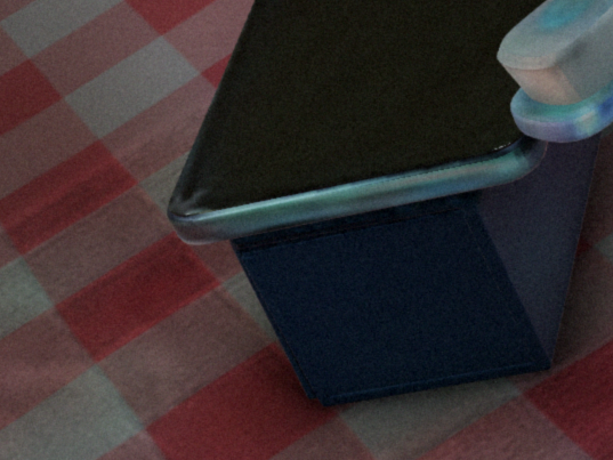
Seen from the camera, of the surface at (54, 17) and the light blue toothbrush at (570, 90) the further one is the surface at (54, 17).
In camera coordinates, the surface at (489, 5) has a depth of 48.5 centimeters.
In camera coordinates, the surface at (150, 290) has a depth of 55.5 centimeters.
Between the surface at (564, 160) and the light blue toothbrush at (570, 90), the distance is 15.8 centimeters.
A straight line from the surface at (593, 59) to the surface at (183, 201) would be 14.5 centimeters long.
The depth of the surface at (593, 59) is 34.5 centimeters.
